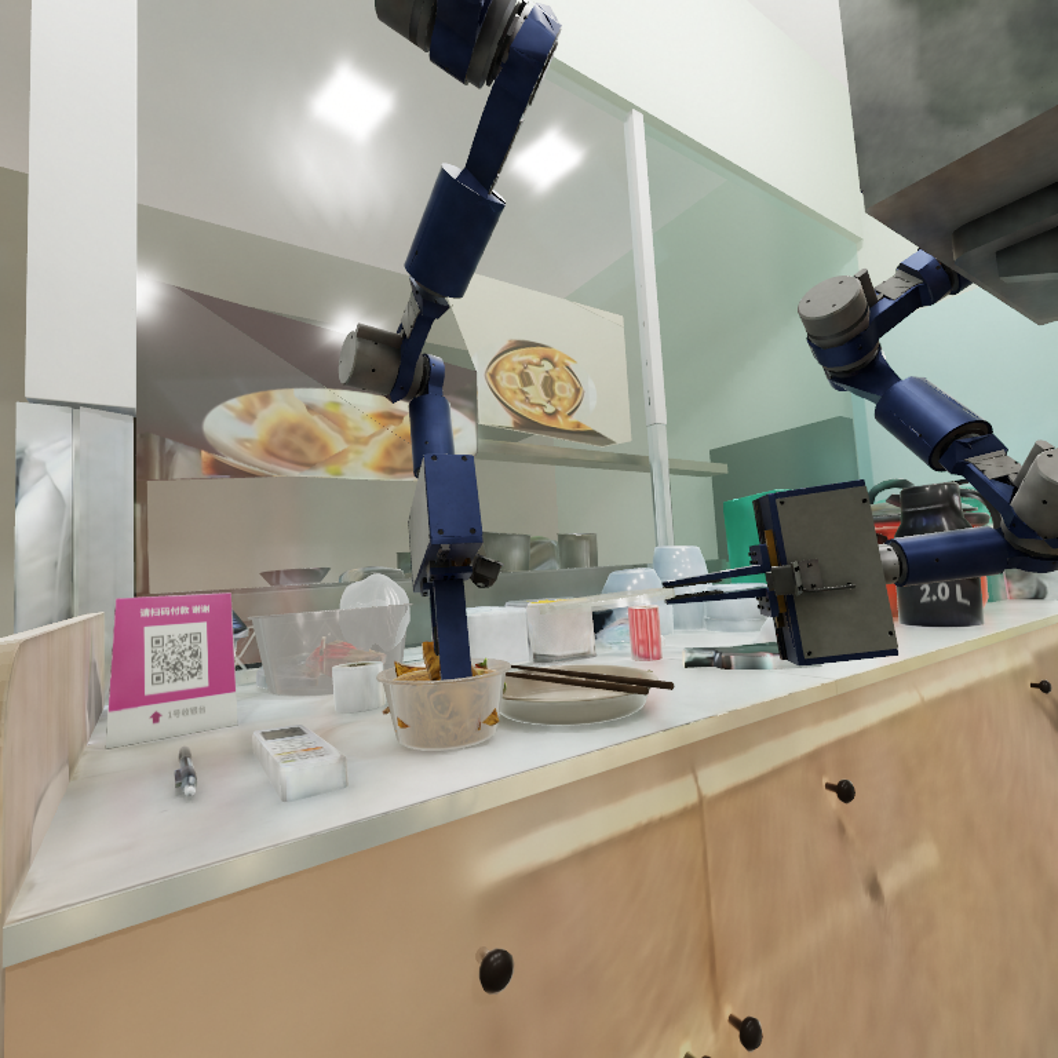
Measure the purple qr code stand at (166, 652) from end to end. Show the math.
Real size: about 15.5 cm
Edge pixels: (164, 596), (171, 736)
Size in pixels = sqrt((171 - 164)^2 + (736 - 596)^2) = 140 px
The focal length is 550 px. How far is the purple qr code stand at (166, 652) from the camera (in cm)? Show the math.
Depth = focal length * real size / size in pixels = 550 * 15.5 / 140 = 60.9 cm
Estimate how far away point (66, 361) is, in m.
0.77
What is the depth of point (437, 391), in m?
0.57
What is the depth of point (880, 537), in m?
1.24
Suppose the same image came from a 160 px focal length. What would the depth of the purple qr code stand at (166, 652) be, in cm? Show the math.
Depth = focal length * real size / size in pixels = 160 * 15.5 / 140 = 17.7 cm
